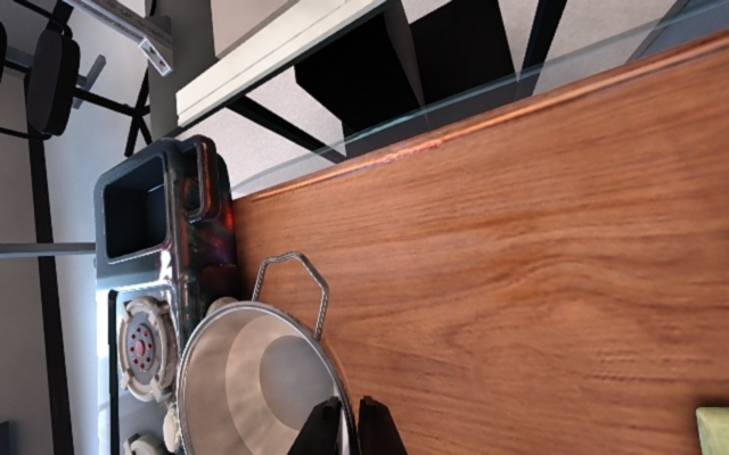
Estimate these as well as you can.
Please tell me the depth of the spot at pixel (605,110) as seen from the camera.
=> 11.1 cm
How far from the spot at pixel (688,292) is the spot at pixel (725,121)?
=> 7.0 cm
what is distance of the spot at pixel (615,355) to the camera
=> 10.7 cm
Quick one: depth of the spot at pixel (347,167)?
=> 17.0 cm
How far is the spot at pixel (347,167) away from the spot at pixel (605,110)?
=> 13.8 cm
Find the depth of the spot at pixel (603,414).
=> 10.8 cm
What's the distance from my viewpoint to the spot at pixel (386,317)?
=> 15.4 cm
